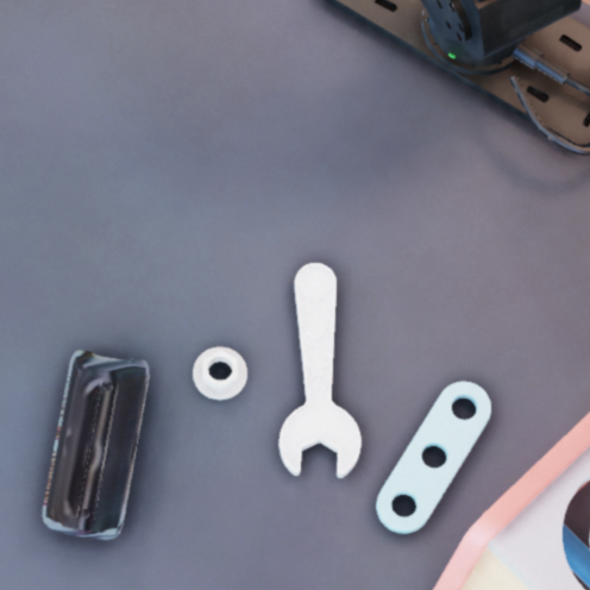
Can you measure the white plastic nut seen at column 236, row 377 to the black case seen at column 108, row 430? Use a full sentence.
A string stretched from the white plastic nut seen at column 236, row 377 to the black case seen at column 108, row 430 would measure 8 centimeters.
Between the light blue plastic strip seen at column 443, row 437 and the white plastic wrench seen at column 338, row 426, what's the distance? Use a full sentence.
The estimated distance from the white plastic wrench seen at column 338, row 426 to the light blue plastic strip seen at column 443, row 437 is 6 centimeters.
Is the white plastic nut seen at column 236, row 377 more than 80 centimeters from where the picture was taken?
yes
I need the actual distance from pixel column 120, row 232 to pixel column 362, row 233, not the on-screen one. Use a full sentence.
Between pixel column 120, row 232 and pixel column 362, row 233, the distance is 15 centimeters.
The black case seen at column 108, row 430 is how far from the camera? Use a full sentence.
From the lens, the black case seen at column 108, row 430 is about 184 centimeters away.
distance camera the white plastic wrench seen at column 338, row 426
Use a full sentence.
The white plastic wrench seen at column 338, row 426 sits 184 centimeters from the camera.
